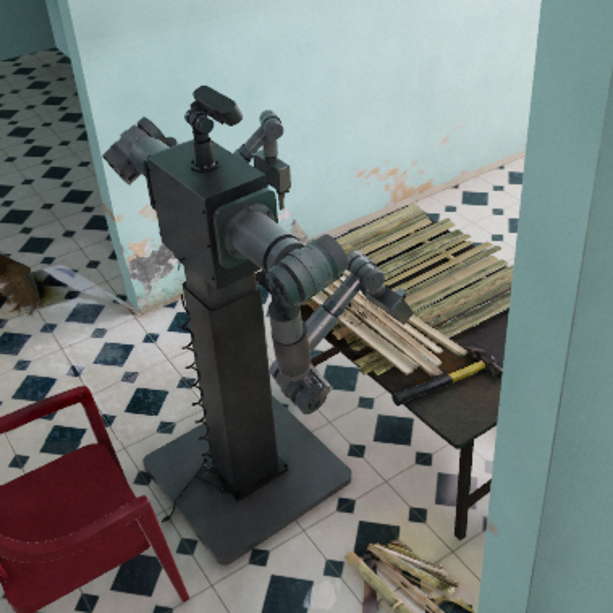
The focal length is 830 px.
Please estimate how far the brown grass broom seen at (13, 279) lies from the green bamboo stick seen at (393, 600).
2.12 m
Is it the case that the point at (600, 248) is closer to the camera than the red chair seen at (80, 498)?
Yes
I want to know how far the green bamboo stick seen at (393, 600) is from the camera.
2.25 m
